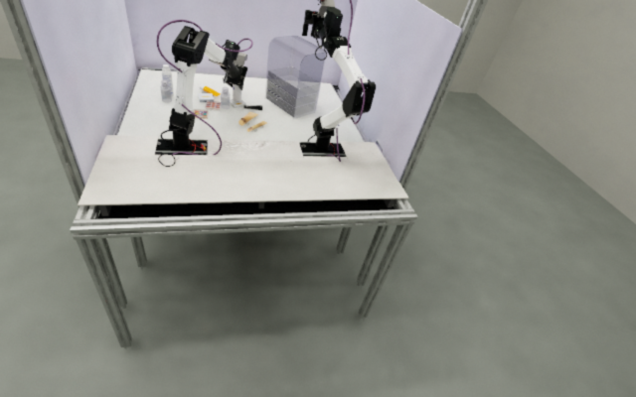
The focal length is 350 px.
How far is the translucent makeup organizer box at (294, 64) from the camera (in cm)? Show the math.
Actual size ≈ 38.7 cm
Endpoints: (286, 113), (299, 36)
Size in the image = √((299 − 286)² + (113 − 36)²) = 78 px
Distance = focal length × actual size ÷ size in the image = 350 × 38.7 ÷ 78 = 173.7 cm
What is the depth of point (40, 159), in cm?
234.8
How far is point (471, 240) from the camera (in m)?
2.468
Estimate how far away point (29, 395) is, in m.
1.348
